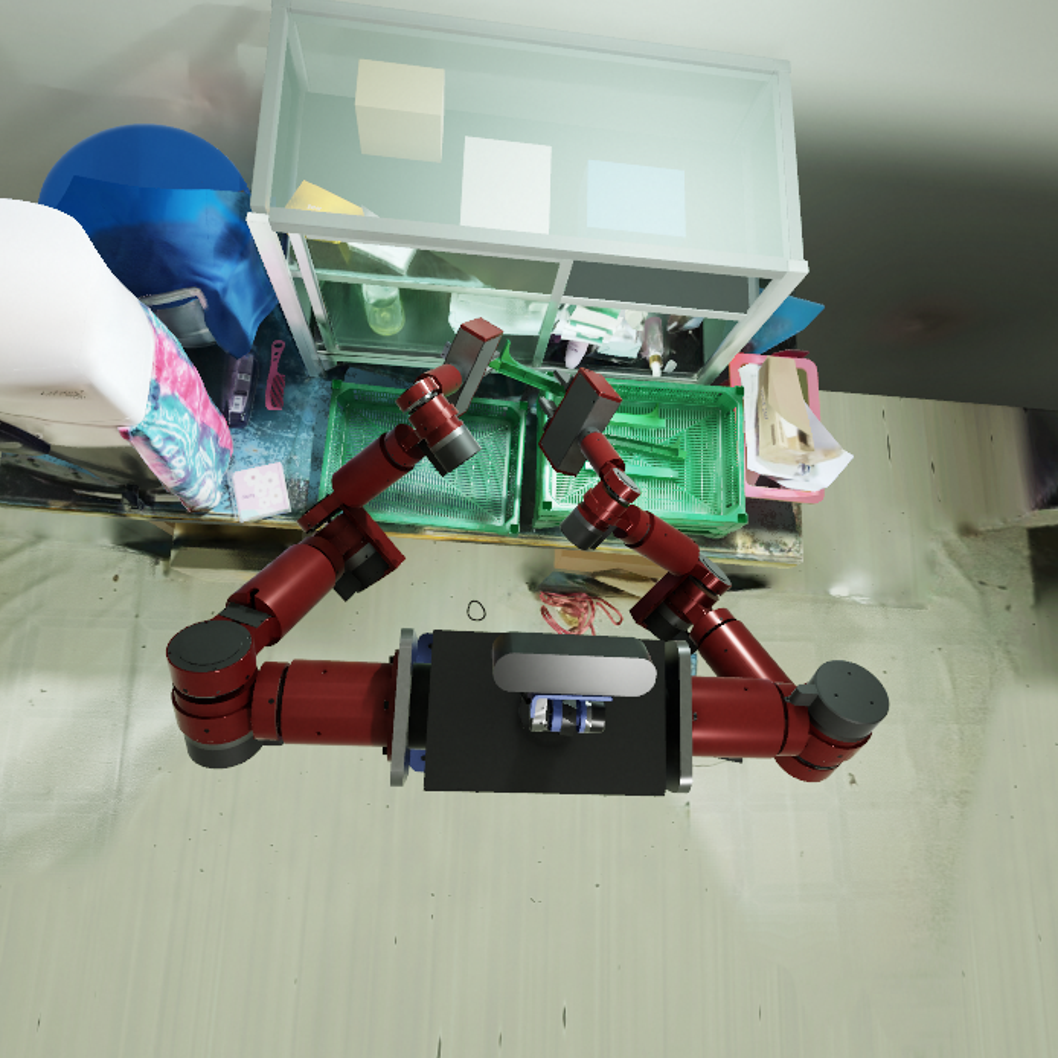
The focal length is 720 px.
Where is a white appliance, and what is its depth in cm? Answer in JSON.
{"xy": [54, 328], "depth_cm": 90.8}
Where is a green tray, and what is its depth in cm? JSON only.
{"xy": [520, 410], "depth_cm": 154.4}
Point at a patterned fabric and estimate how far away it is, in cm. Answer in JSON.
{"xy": [188, 456], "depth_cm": 123.5}
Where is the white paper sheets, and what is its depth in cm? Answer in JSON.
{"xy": [781, 471], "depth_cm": 150.7}
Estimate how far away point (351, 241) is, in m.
1.11
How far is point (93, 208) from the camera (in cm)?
117.4
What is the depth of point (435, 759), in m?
0.82
